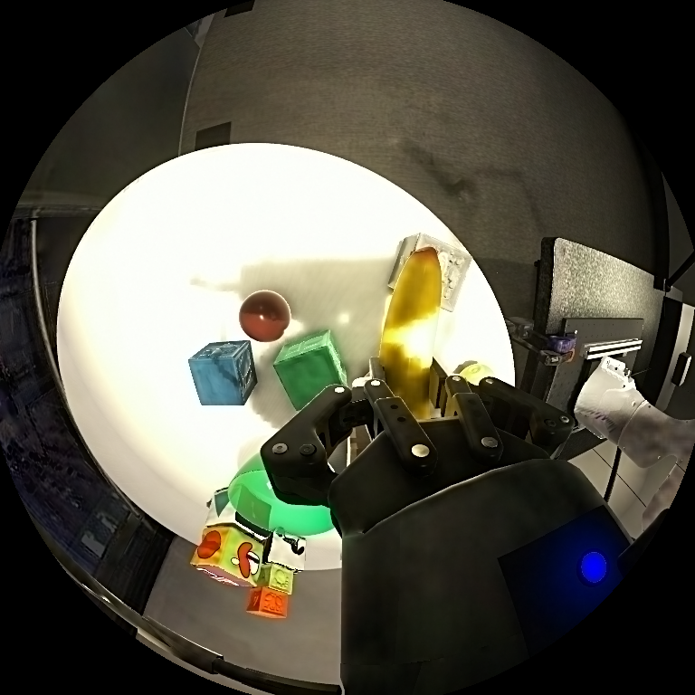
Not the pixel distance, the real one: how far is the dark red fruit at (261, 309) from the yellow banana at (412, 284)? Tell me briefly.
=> They're about 13.2 cm apart.
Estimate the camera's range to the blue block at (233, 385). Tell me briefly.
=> 22.7 cm from the camera.
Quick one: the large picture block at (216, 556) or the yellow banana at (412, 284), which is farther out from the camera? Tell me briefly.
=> The large picture block, by depth.
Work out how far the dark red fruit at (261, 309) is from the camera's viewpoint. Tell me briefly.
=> Its depth is about 20.7 cm.
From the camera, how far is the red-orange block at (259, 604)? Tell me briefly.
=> Around 24.1 cm.
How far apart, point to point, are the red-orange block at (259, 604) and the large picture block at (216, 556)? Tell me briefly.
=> About 16.3 cm apart.
